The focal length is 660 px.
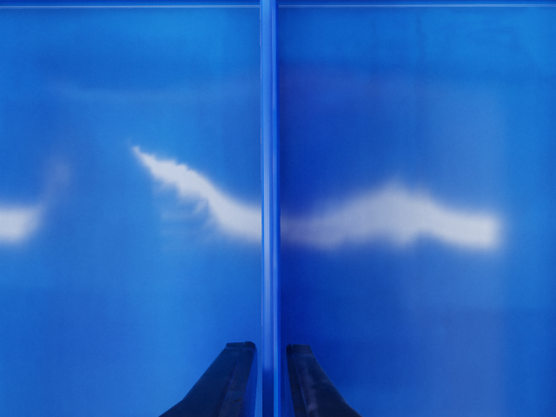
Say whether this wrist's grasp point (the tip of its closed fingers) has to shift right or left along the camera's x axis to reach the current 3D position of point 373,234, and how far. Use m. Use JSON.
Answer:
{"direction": "right", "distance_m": 0.028}

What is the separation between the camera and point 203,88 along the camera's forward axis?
0.178 meters

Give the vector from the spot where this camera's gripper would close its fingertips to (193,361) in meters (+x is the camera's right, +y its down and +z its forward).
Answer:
(-0.021, 0.015, 0.041)

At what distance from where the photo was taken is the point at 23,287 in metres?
0.179

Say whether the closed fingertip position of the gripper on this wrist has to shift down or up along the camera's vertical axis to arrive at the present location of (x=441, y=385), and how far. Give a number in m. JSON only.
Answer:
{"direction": "down", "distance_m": 0.021}

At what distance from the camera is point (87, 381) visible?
17.9cm

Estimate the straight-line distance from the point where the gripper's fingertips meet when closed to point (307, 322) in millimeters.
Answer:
42

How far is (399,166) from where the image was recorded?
0.583 feet

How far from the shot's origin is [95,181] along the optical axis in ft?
0.584

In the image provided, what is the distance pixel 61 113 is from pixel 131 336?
63mm

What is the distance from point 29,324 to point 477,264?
0.398 ft

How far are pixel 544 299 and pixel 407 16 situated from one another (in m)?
0.084

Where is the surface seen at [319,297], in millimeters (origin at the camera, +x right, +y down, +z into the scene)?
(11, 24, 178)

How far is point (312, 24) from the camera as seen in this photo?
17.7cm

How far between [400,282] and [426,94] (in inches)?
2.00

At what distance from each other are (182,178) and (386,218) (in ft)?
0.182

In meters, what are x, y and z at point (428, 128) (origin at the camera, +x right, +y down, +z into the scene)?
(0.040, -0.021, 0.178)

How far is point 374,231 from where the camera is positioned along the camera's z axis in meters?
0.178

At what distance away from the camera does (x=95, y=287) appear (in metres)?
0.179

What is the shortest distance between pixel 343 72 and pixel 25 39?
0.280 feet

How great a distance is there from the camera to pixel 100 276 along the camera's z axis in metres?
0.178

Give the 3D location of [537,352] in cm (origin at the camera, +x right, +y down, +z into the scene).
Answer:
(7.0, 3.9, 17.8)
